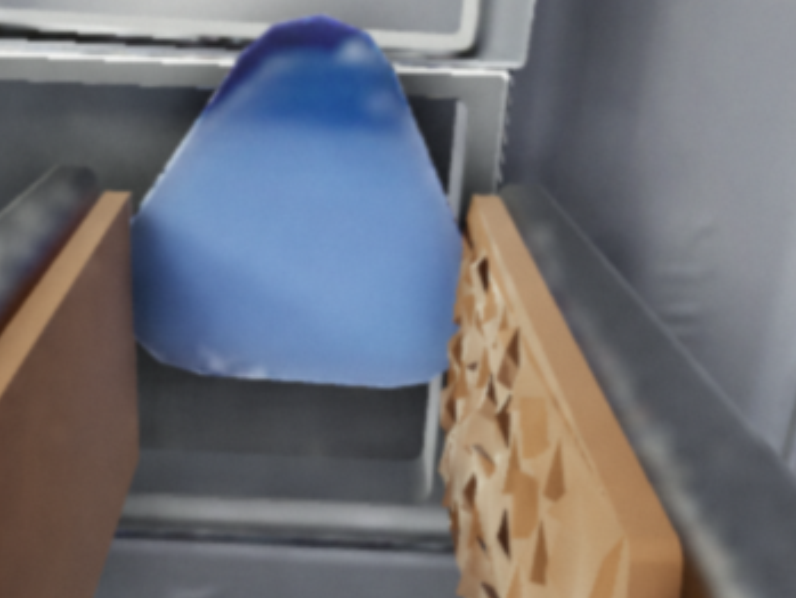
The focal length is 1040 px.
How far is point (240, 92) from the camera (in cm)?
7.7
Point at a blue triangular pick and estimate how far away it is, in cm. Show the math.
Pixel: (299, 236)
Edge pixels: (291, 381), (303, 16)
Size in the image = √((303 − 291)² + (381 − 16)²) = 365 px
Actual size ≈ 2.9 cm
Depth = focal length × actual size / size in the image = 1040 × 2.9 / 365 = 8.3 cm
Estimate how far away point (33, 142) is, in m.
0.092
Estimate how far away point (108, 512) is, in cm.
7.8
